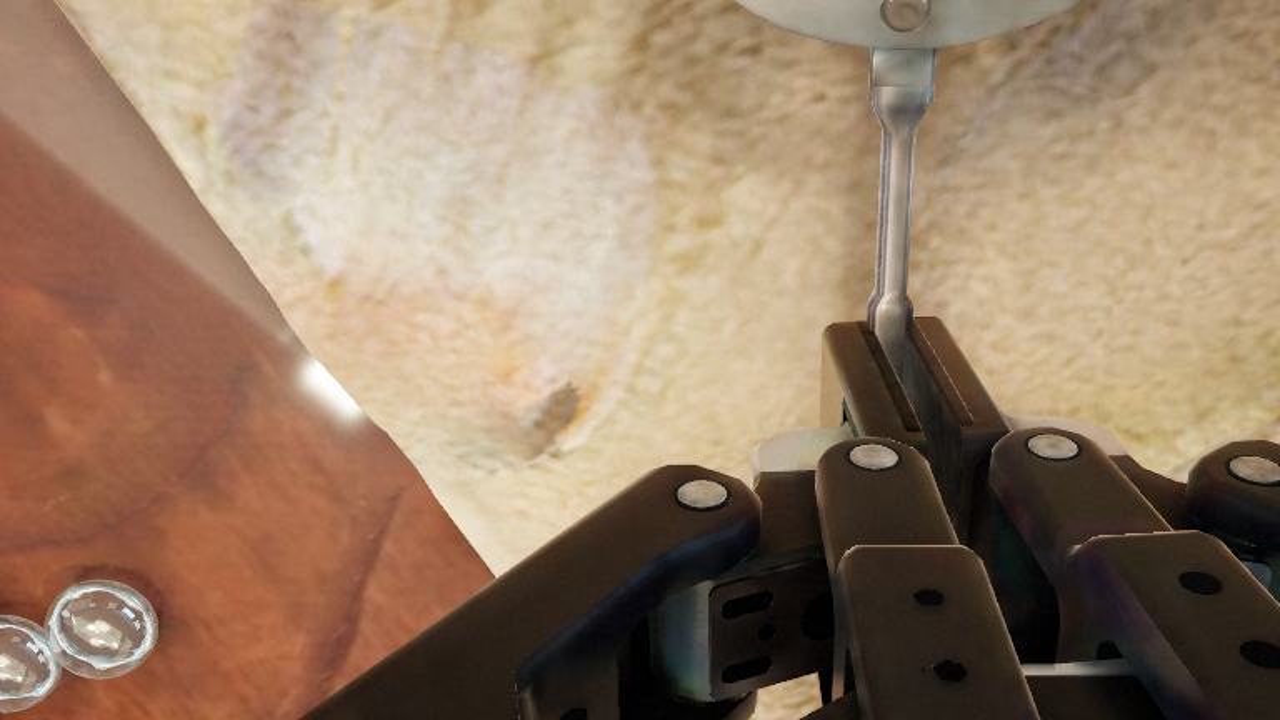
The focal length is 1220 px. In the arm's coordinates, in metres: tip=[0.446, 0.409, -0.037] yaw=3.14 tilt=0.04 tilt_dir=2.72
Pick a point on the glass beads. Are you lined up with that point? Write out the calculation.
Glass beads: at (105, 612)
Going straight down, the gripper lands at: (845, 311)
Offset right in the picture ≈ -0.127 m
Offset up in the picture ≈ -0.051 m
Picture right, in the arm's axes = (cos(yaw), sin(yaw)) = (cos(3.14), sin(3.14)) = (-1.000, 0.002)
Picture up, in the arm's axes = (-sin(yaw), cos(yaw)) = (-0.002, -1.000)
Move = offset right · picture right + offset up · picture up = -0.127 · (-1.000, 0.002) + (-0.051) · (-0.002, -1.000) = (0.127, 0.051) m
New position = tip + move = (0.446, 0.409) + (0.127, 0.051) = (0.573, 0.460) m
Length of the move = √(0.127² + 0.051²) = 0.137 m
Lined up (within 0.02 m)? 0.137 ≥ 0.02, so no
